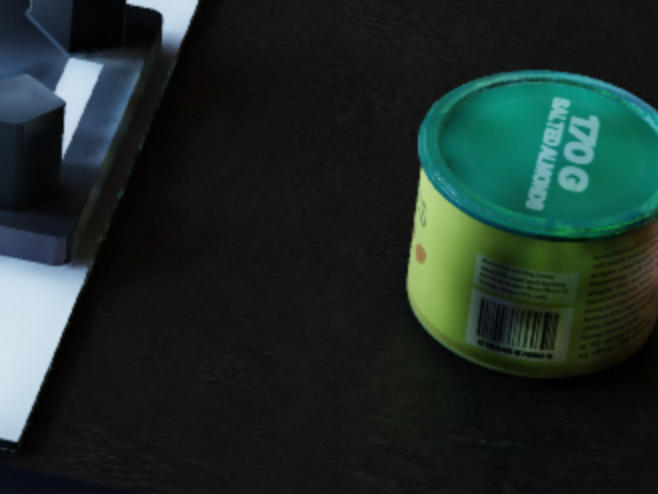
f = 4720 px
Let me know the depth of the black double post stand seen at [3, 169]. Around 5.1 feet
Estimate the camera's range to the point at [321, 417]. Around 5.0 feet
How far away does the point at [29, 49] sit from the point where this was shot? Around 5.3 feet
I need the actual distance from the black double post stand seen at [3, 169] to the point at [311, 249], not the on-screen one. Around 0.4 feet
How much distance separates the camera from the point at [557, 303]? Around 5.0 feet
Camera-to-point at [311, 249] range? Around 5.2 feet
How much distance separates the camera from the point at [195, 453]? Around 4.9 feet
